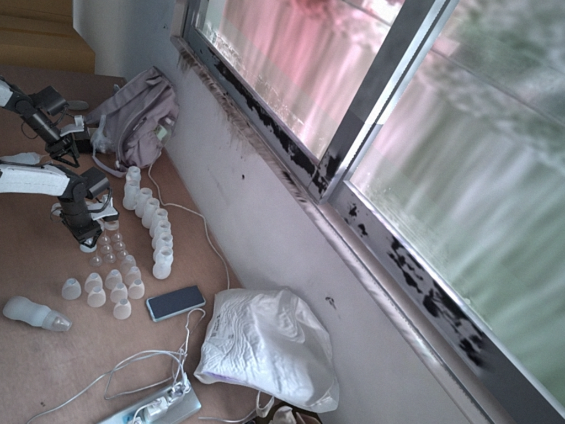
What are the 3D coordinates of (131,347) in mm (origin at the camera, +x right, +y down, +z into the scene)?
(-384, 345, 888)

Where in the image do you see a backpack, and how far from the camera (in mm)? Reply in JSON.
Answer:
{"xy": [134, 122], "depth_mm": 1374}

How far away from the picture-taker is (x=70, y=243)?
1.045 meters

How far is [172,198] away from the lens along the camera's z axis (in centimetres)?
135.2

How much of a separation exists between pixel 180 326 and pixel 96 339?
20.6 centimetres

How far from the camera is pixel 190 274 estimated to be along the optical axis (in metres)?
1.120

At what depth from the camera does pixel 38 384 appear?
76.1cm

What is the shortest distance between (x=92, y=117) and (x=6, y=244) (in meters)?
0.674

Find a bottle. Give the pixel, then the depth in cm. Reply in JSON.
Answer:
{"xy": [16, 306], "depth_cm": 81.3}

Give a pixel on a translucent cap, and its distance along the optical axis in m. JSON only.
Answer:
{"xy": [94, 296], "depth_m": 0.911}

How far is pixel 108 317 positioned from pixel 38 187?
380mm

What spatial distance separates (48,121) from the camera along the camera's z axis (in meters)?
1.049

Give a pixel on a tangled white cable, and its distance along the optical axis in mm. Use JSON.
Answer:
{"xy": [122, 361], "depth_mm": 796}

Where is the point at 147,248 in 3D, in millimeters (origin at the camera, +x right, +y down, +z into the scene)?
(-440, 117, 1133)

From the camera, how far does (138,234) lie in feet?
3.807

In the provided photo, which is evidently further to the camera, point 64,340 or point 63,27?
point 63,27

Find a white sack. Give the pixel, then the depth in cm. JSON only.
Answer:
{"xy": [273, 353], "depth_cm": 86.8}

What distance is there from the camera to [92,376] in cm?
81.0

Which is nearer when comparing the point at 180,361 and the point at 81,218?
the point at 180,361

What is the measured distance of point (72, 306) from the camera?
91.0 centimetres

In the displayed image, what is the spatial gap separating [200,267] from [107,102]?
813 mm
